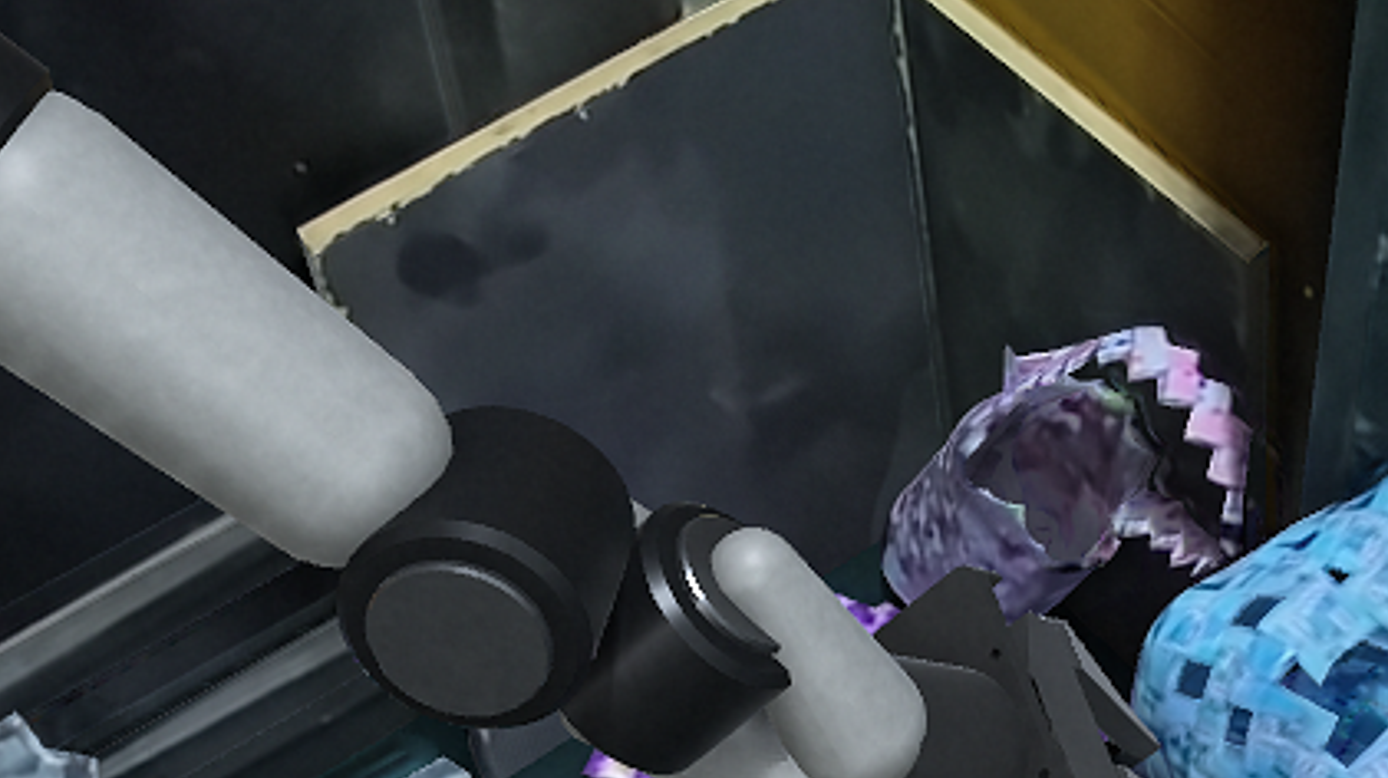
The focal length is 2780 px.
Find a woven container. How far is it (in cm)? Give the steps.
Pixel: (1013, 499)
Endpoints: (1044, 352), (1079, 582)
Span in pixels = √((1079 - 1044)² + (582 - 352)²) = 233 px
Physical span ≈ 9.9 cm
Depth = focal length · physical span / span in pixels = 2780 · 9.9 / 233 = 118.1 cm
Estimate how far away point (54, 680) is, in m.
1.110
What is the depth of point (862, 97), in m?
1.154
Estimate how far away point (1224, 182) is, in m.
1.042
